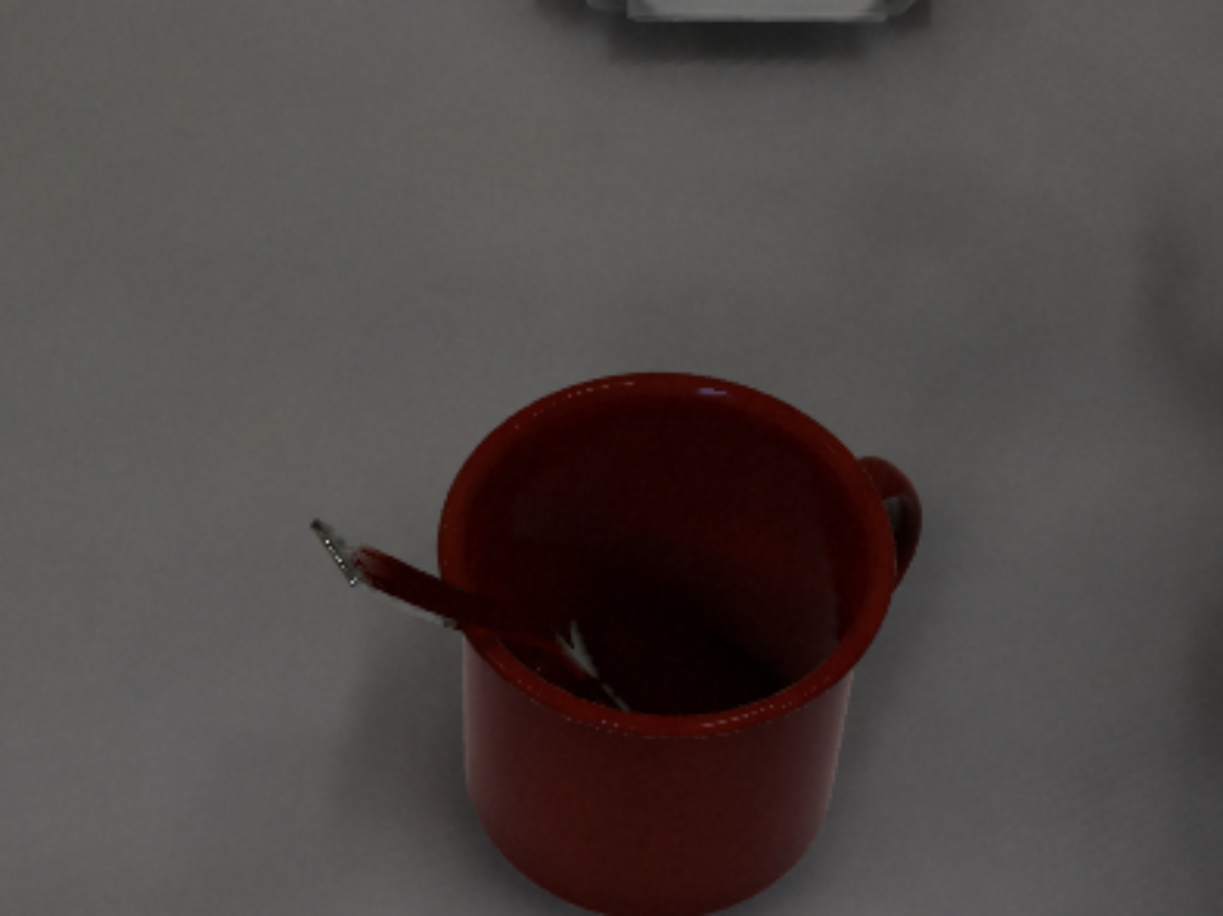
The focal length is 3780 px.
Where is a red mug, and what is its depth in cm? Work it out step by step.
Pixel: (616, 495)
Endpoints: (553, 896), (730, 382)
Size in pixels = √((730 - 553)² + (896 - 382)²) = 544 px
True size ≈ 11.3 cm
Depth = focal length · true size / size in pixels = 3780 · 11.3 / 544 = 78.5 cm
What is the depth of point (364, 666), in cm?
83.5
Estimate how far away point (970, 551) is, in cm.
86.0
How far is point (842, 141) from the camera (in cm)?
93.2
